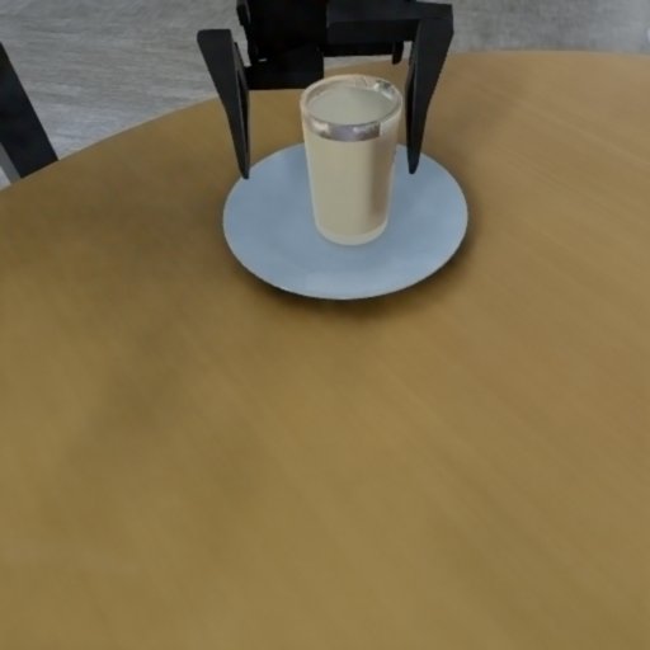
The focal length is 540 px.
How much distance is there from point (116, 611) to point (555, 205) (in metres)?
0.347

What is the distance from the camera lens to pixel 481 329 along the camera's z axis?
0.306m

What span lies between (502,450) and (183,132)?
0.349 m

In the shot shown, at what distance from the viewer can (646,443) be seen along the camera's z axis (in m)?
0.259

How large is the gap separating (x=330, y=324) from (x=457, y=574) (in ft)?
0.476

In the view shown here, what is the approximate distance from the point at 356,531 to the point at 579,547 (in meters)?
0.095

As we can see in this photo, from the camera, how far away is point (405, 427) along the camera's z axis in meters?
0.270

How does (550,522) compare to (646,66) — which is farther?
(646,66)

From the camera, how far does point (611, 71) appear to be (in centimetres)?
47.9

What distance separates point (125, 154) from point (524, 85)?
1.120 feet

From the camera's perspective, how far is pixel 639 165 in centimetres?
39.4

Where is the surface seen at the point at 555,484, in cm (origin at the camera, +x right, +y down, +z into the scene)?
(10.6, 7.3, 24.9)

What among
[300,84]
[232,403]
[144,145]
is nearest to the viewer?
[232,403]

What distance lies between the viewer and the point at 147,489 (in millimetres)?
255

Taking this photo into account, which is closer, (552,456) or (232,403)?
(552,456)

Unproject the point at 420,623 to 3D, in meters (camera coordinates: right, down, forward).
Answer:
(0.038, 0.119, 0.216)

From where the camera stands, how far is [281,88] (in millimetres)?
371

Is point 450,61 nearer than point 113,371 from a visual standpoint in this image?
No

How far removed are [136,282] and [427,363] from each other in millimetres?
186

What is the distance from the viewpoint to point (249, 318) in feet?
1.043

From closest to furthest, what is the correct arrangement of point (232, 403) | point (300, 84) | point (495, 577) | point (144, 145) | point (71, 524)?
point (495, 577) → point (71, 524) → point (232, 403) → point (300, 84) → point (144, 145)

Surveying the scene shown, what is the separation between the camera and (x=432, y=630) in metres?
0.214

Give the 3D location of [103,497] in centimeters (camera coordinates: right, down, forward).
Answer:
(-10.3, 8.0, 25.3)
